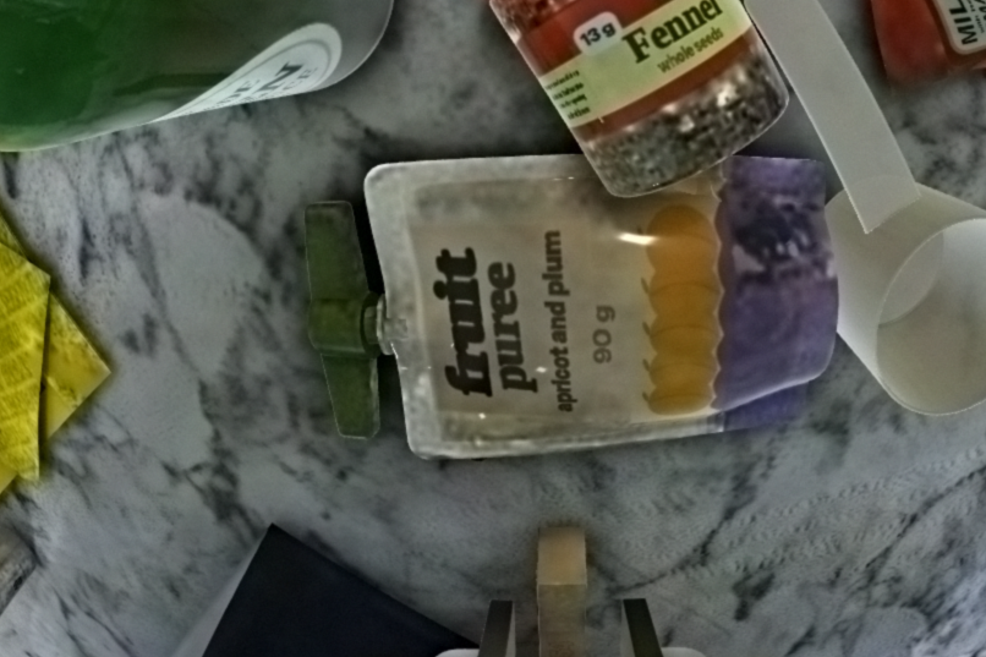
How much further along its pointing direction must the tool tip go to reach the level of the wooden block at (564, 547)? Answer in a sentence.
Only counting the approach direction, the wooden block at (564, 547) is forward of the fingertip plane by 0.009 metres.

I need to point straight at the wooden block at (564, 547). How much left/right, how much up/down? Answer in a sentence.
Centering the claw on the wooden block at (564, 547) means moving it 0.001 metres to the left and 0.023 metres up.

